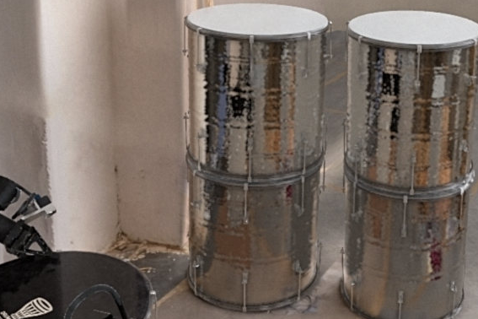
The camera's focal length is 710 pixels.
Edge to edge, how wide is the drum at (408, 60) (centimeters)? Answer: 37
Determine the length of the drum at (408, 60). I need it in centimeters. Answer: 56
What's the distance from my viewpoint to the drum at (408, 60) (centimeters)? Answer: 193
